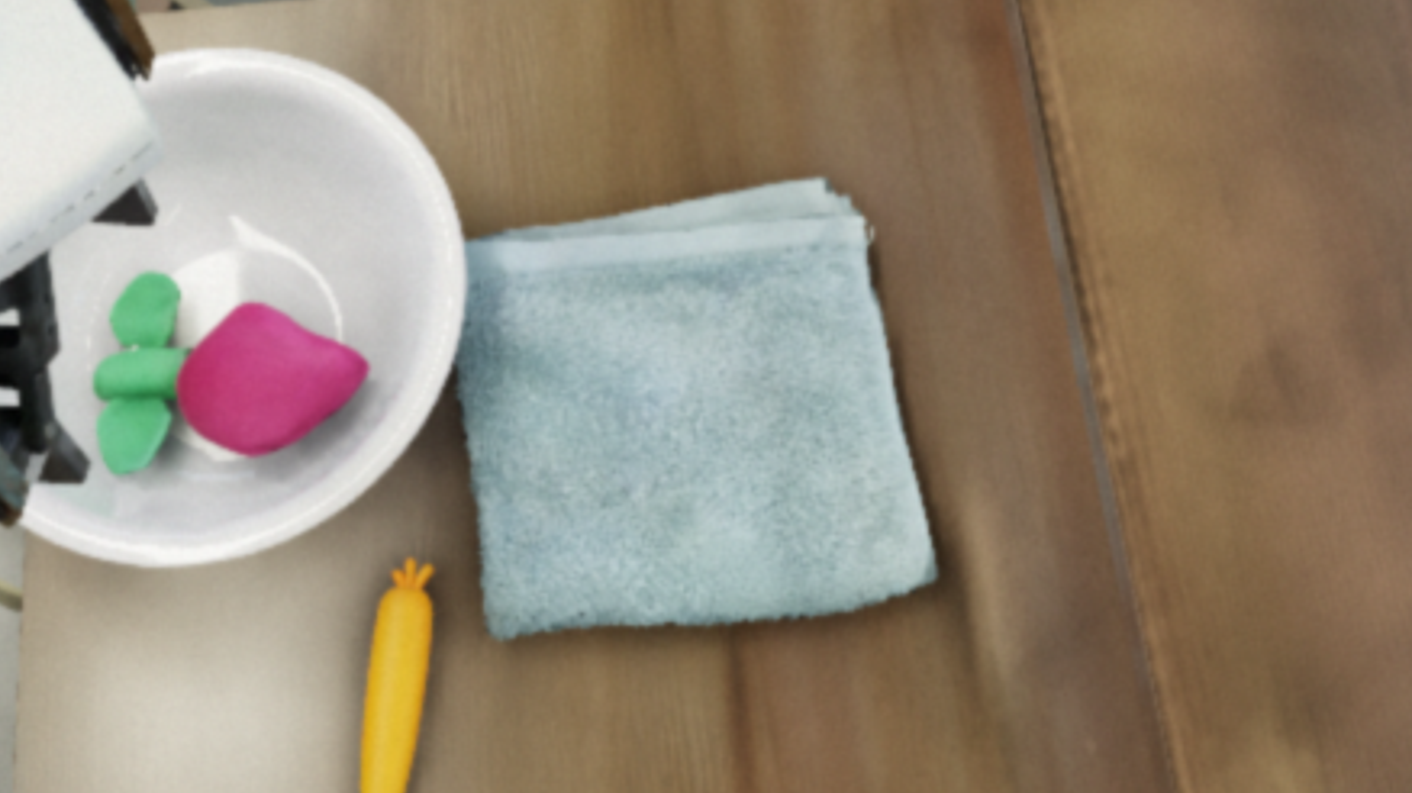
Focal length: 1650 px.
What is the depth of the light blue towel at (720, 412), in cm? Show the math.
True size ≈ 16.8 cm
Opposite edges: (471, 454), (892, 384)
Size in pixels = √((892 − 471)² + (454 − 384)²) = 427 px
Distance = focal length × true size / size in pixels = 1650 × 16.8 / 427 = 64.9 cm
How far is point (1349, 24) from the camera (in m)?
0.571
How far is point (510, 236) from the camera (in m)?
0.674
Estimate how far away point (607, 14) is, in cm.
74.0
